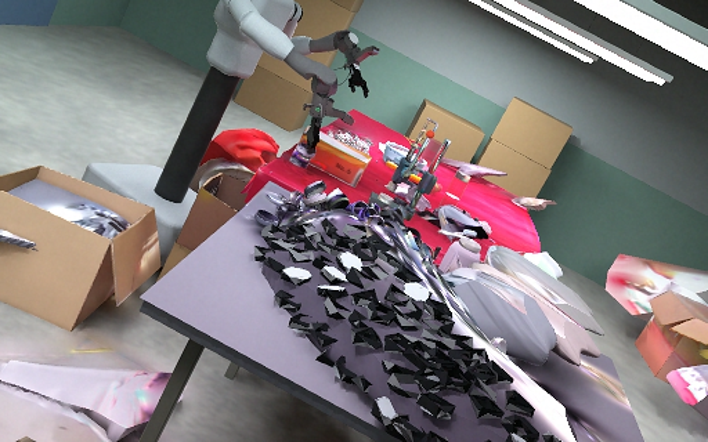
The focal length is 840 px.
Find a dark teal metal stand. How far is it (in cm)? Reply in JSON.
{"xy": [404, 169], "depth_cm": 322.6}
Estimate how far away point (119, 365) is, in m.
2.743
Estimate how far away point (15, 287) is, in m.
2.733
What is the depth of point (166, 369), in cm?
285.7
